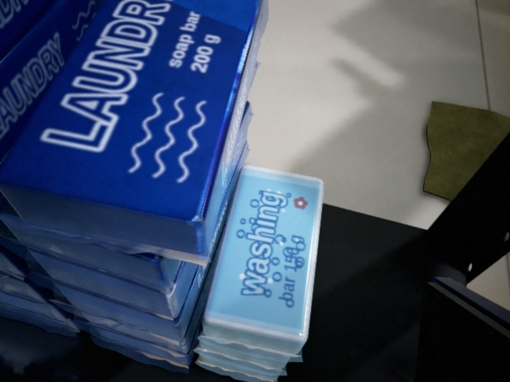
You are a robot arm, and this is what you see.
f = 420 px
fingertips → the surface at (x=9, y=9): 12.9 centimeters.
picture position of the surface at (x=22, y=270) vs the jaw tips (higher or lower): Higher.
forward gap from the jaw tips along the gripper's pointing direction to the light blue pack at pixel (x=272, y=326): 10.3 centimeters.
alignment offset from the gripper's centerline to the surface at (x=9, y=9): Left: 7.2 centimeters, up: 8.6 centimeters.
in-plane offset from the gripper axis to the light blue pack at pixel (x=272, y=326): Right: 2.0 centimeters, down: 4.2 centimeters.
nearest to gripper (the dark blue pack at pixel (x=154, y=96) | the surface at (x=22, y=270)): The dark blue pack at pixel (x=154, y=96).
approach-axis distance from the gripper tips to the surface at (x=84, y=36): 7.3 centimeters.
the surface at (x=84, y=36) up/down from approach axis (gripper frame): Up: 8.0 centimeters.
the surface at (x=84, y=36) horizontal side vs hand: Left.
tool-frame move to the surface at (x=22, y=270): Left: 9.2 centimeters, down: 1.5 centimeters, forward: 10.2 centimeters.
